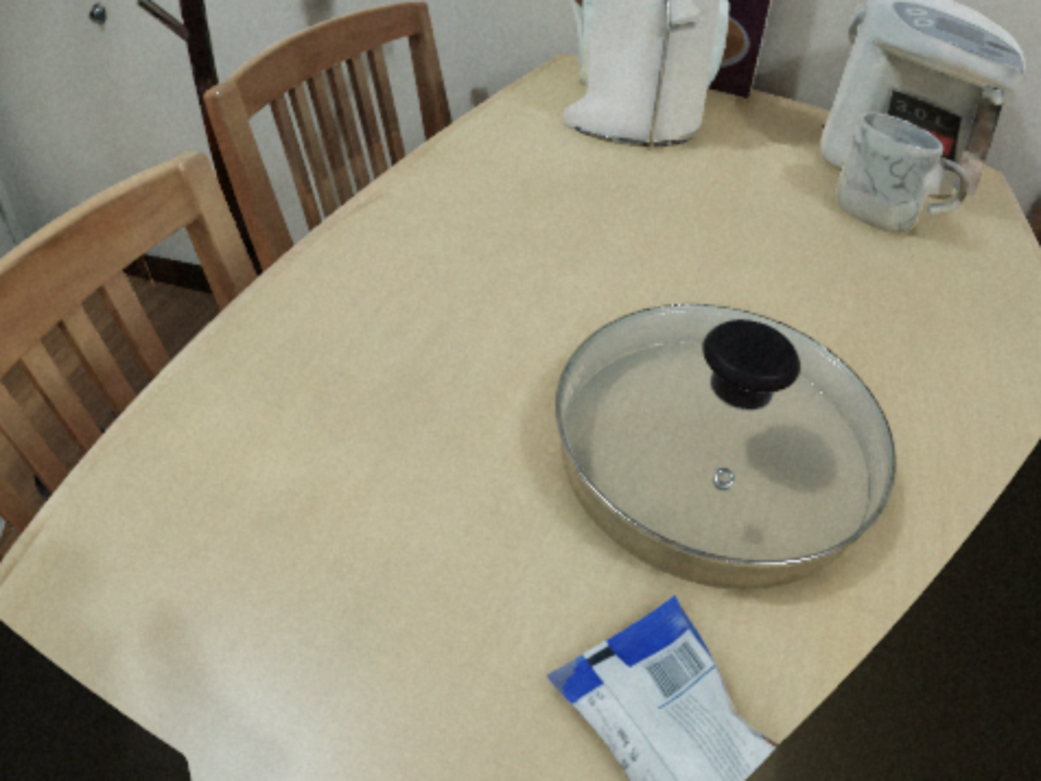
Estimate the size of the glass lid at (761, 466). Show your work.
True span ≈ 19.5 cm
Edge pixels: (564, 368), (873, 522)
Apparent span = √((873 − 564)² + (522 − 368)²) = 345 px
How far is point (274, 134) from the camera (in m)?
1.233
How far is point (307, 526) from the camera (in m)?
0.344
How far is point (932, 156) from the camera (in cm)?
53.4
